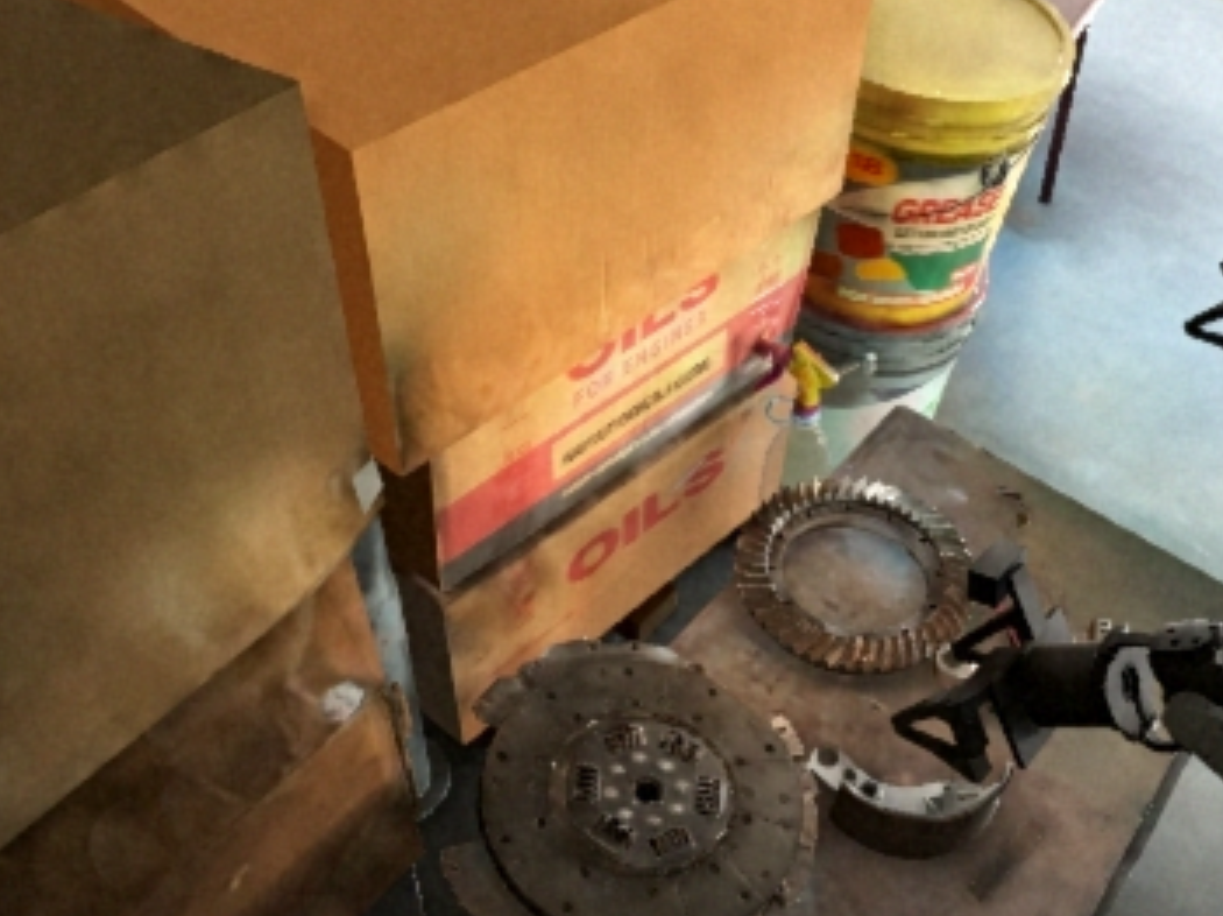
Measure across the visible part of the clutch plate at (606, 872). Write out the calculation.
True size ≈ 30.1 cm
Opposite edges: (496, 732), (785, 877)
Apparent size = √((785 - 496)² + (877 - 732)²) = 323 px
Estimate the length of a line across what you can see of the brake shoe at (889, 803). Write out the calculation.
True size ≈ 16.1 cm
Opposite edges: (828, 796), (992, 815)
Apparent size = √((992 - 828)² + (815 - 796)²) = 165 px
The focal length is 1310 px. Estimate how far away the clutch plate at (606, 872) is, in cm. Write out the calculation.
Depth = focal length · true size / apparent size = 1310 · 30.1 / 323 = 122.1 cm
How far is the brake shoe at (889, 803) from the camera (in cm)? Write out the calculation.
Depth = focal length · true size / apparent size = 1310 · 16.1 / 165 = 127.8 cm
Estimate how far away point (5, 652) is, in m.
0.830
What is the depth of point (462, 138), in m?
1.024
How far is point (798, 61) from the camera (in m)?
1.338
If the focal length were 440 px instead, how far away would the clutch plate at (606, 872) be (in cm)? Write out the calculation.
Depth = focal length · true size / apparent size = 440 · 30.1 / 323 = 41.0 cm
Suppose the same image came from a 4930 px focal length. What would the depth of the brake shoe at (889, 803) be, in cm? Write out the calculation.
Depth = focal length · true size / apparent size = 4930 · 16.1 / 165 = 481.0 cm
